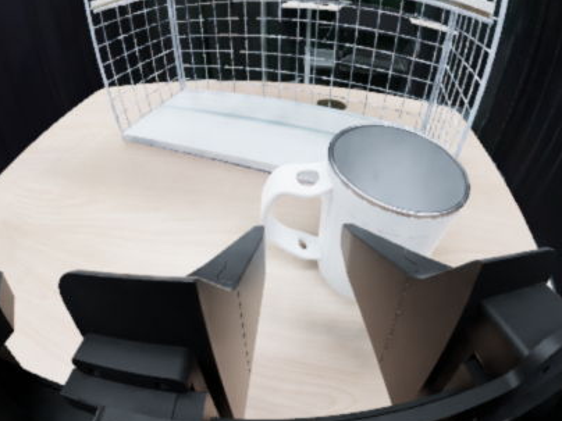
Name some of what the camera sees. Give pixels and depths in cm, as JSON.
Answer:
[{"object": "white mug", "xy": [367, 177], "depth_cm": 20.0}, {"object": "wire rack", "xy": [209, 131], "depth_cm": 32.6}]

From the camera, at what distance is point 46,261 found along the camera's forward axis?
0.204 m

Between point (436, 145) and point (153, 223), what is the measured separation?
0.798ft

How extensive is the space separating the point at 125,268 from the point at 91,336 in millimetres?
193

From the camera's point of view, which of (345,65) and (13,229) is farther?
(345,65)

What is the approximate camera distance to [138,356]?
0.128ft

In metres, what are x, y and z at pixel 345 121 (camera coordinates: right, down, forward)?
(0.084, -0.116, 0.343)

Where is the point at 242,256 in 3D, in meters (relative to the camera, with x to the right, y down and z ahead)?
(-0.011, 0.013, 0.077)

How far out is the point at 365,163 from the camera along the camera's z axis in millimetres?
191

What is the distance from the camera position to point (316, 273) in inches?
8.23

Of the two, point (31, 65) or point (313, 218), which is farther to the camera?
point (31, 65)

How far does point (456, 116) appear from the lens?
42.1 centimetres

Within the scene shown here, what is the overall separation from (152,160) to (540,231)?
146.6 centimetres

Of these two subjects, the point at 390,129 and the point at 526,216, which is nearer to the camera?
the point at 390,129

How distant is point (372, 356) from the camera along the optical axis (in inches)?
6.36

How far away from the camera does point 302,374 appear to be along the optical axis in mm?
155

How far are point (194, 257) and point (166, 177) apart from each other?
0.390 ft

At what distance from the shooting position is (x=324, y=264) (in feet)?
0.616
